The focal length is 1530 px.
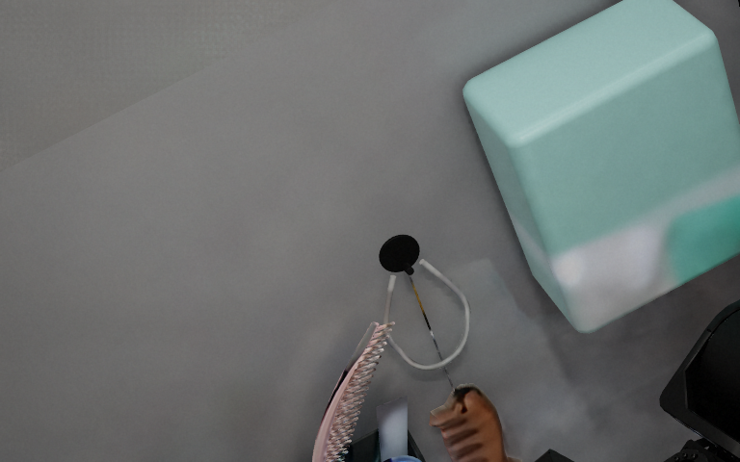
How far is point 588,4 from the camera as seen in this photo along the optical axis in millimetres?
1090

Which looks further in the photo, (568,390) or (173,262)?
(568,390)

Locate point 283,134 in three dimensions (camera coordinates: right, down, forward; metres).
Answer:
(-0.060, -0.067, 1.064)

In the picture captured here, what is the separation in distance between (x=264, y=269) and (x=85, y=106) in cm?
19.0

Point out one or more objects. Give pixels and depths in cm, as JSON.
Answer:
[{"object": "pale grey tube", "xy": [398, 413], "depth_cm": 118.6}]

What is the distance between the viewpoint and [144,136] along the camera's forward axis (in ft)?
3.38

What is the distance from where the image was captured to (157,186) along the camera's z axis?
1.05m

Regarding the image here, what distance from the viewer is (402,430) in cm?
119.2

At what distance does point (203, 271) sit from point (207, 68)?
0.521 ft

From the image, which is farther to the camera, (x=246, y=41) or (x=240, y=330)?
(x=240, y=330)

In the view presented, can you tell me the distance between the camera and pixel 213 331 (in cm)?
112.7

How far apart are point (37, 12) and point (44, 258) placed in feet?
0.59

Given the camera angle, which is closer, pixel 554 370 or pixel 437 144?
pixel 437 144

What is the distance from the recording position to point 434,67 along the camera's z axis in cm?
107.6

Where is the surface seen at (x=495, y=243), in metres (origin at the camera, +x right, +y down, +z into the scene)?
(0.096, 0.009, 1.170)

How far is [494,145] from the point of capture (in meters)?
1.06

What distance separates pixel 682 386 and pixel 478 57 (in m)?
0.27

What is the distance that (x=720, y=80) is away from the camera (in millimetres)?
1038
